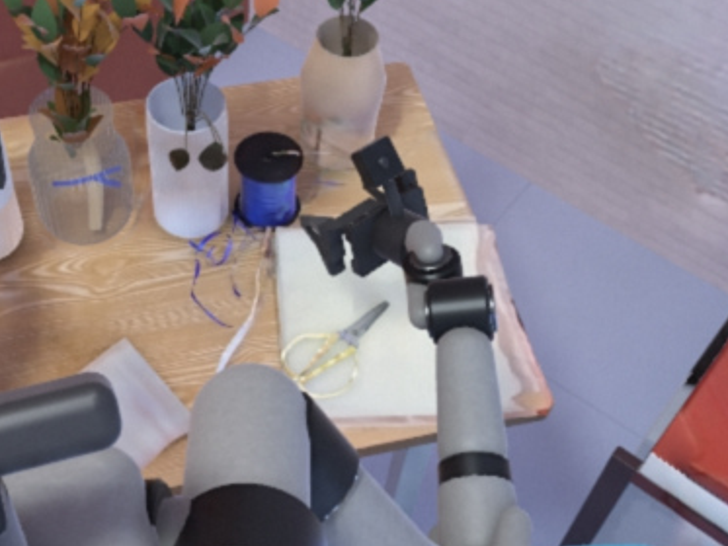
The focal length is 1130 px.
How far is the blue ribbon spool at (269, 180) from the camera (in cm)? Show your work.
Real size ~ 12.6 cm
Edges: (269, 130), (269, 227)
Size in the image = 227 - 130 = 97 px
Distance from the camera = focal length * real size / size in the image = 1130 * 12.6 / 97 = 146.8 cm
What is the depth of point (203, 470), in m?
0.69
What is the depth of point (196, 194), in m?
1.39
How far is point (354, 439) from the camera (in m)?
1.29
